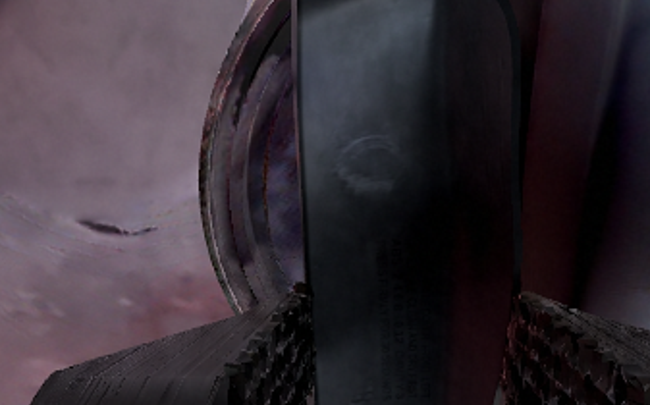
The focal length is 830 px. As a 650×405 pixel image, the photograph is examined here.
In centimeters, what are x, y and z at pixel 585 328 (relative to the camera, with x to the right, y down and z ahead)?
(3.6, 1.7, 11.3)

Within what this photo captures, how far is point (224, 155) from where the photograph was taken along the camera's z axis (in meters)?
0.195

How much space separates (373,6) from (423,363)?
0.084 metres

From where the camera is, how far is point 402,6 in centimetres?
11.8

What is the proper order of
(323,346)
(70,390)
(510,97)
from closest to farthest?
(70,390)
(510,97)
(323,346)

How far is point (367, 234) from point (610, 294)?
70 mm

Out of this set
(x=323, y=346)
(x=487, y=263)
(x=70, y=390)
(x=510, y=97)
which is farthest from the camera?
(x=323, y=346)

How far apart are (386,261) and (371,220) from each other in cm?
1.1

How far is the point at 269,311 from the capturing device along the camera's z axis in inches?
5.17

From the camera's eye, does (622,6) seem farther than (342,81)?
Yes

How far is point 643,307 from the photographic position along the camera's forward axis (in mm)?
192

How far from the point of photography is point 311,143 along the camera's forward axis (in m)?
0.134

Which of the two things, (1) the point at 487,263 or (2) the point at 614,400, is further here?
(1) the point at 487,263

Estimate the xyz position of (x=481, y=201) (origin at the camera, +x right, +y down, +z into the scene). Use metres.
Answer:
(0.026, 0.000, 0.139)

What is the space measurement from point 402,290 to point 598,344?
0.199 feet

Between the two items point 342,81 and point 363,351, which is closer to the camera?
point 342,81

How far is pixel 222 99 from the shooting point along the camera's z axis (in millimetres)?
184

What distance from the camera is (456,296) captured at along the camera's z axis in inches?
6.27

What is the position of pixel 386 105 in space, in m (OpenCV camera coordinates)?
(0.010, -0.016, 0.132)

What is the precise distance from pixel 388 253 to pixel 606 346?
58mm

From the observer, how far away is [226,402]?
0.090 metres

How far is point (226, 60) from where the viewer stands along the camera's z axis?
17.7 cm

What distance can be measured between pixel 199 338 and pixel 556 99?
9.4 cm
